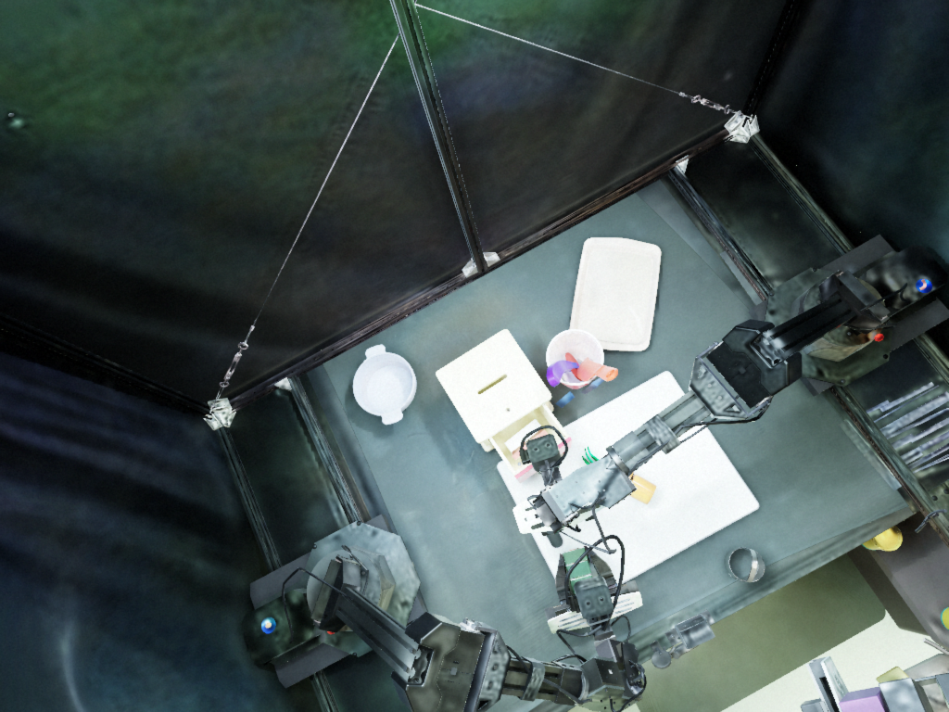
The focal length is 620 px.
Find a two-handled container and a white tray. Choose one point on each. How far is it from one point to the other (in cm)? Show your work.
Two-handled container: pixel (375, 384), depth ≈ 121.3 cm
White tray: pixel (613, 305), depth ≈ 119.0 cm
Offset across the image ≈ 48.5 cm
Depth offset = 121.3 - 119.0 = 2.3 cm
Distance = sqrt(offset across the image^2 + depth offset^2) = sqrt(48.5^2 + 2.3^2) = 48.6 cm
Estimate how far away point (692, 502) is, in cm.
106.4
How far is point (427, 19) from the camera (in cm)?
68.7
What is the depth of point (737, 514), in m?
1.049
